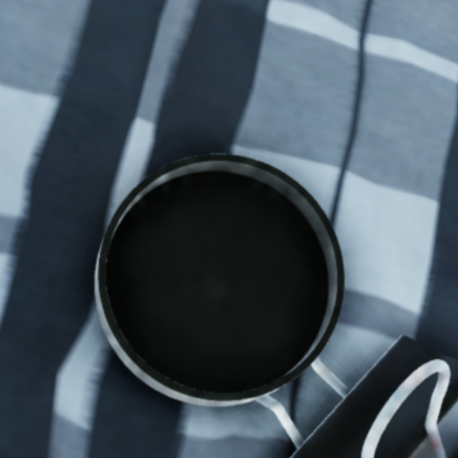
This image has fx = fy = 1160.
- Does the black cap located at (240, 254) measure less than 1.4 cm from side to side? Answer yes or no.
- No
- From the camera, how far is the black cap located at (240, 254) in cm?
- 15.8 cm or so.
